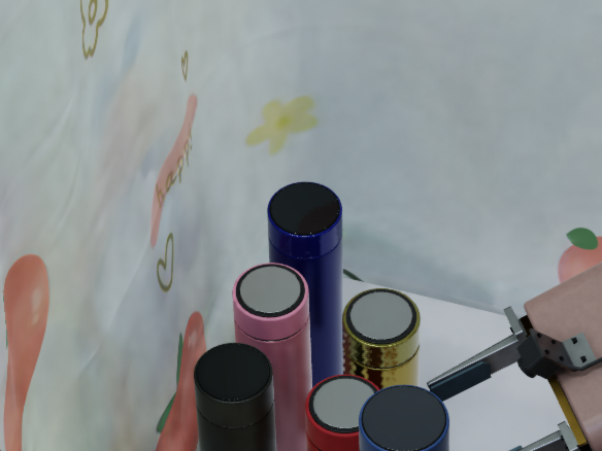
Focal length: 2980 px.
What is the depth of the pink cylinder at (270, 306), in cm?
256.5
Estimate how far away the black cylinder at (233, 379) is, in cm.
248.3
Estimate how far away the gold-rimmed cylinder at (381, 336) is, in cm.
253.9
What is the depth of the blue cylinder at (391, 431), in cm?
209.6
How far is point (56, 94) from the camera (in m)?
2.110
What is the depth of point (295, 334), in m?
2.478
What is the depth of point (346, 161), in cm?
270.0
